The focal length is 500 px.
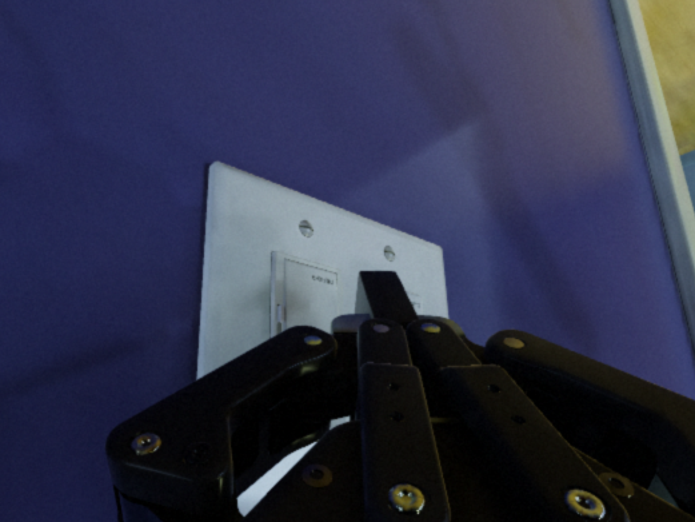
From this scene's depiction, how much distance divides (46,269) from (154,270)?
0.104 ft

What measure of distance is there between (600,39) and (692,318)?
0.954ft

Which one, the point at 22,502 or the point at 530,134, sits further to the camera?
the point at 530,134

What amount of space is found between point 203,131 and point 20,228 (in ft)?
0.249

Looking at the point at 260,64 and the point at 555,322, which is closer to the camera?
the point at 260,64

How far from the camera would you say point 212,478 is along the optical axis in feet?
0.244

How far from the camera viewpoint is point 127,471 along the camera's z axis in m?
0.075

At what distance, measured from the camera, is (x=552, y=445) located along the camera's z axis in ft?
0.278

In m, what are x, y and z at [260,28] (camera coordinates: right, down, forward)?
(-0.040, -0.098, 0.220)

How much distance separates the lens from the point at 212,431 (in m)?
0.084

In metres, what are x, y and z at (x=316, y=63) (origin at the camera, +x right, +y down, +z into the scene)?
(-0.018, -0.090, 0.239)

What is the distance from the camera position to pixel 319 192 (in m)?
0.214

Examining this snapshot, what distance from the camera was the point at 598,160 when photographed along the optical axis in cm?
46.2

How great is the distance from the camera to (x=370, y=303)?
0.473 ft

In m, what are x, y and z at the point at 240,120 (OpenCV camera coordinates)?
(-0.044, -0.054, 0.195)

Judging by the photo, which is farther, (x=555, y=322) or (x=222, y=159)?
(x=555, y=322)

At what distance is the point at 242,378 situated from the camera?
100 millimetres

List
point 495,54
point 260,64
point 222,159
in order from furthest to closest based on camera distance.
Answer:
point 495,54, point 260,64, point 222,159

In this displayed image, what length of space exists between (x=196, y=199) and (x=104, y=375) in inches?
2.71

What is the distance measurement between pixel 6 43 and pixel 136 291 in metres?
0.082

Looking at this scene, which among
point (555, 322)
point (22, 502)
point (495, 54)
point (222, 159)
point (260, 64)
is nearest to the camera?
point (22, 502)

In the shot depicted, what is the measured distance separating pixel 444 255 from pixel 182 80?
0.495 feet

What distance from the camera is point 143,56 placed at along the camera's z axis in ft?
0.566
